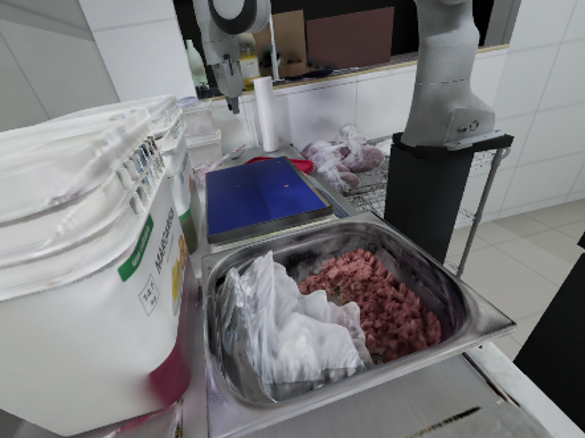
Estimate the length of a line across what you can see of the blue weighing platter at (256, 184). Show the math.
Physical size ≈ 23.4 cm
Edge pixels: (205, 209), (312, 183)
Size in the image = √((312 − 205)² + (209 − 183)²) = 110 px
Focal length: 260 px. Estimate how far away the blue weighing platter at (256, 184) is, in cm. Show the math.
Distance = focal length × physical size / size in the image = 260 × 23.4 / 110 = 55.3 cm
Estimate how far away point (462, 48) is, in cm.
52.3
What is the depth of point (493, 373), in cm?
30.9
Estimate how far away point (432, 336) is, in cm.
31.9
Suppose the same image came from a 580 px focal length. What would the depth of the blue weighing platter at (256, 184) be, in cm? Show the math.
Distance = focal length × physical size / size in the image = 580 × 23.4 / 110 = 123.4 cm
